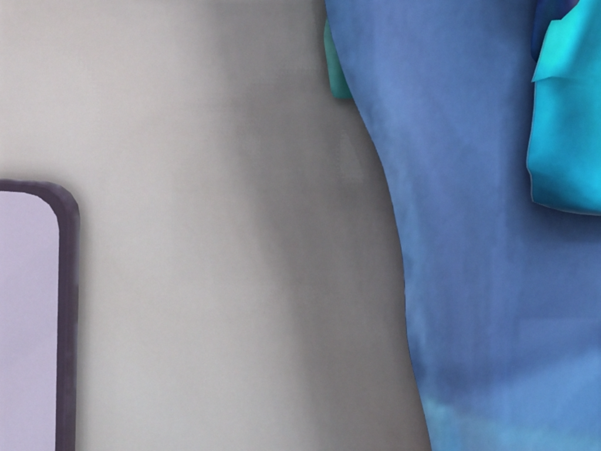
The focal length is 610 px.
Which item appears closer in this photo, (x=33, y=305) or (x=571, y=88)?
(x=571, y=88)

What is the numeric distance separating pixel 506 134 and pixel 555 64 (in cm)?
1.8

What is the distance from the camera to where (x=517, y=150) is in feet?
0.456

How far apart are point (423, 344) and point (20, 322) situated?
11.3 cm

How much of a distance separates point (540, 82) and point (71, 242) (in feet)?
0.424

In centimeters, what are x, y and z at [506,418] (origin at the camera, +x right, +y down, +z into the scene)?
(4.9, 4.6, 14.6)

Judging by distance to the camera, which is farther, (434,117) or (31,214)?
(31,214)

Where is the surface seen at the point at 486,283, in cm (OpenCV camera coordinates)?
(4.4, 1.4, 14.3)

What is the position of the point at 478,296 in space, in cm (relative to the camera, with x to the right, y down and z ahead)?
(4.2, 1.7, 14.4)

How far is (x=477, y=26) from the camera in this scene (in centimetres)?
13.7

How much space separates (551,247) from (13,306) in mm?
145

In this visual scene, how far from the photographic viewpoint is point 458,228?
143mm

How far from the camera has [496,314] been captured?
143 mm

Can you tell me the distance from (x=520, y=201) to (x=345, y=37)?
0.055 meters

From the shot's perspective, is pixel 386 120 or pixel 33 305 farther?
pixel 33 305

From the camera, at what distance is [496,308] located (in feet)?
0.470

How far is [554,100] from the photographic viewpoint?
0.131 meters

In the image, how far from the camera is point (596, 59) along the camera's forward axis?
0.126 meters

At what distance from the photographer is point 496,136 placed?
5.48 inches

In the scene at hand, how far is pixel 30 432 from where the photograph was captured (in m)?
0.178

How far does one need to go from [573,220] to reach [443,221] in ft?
0.096
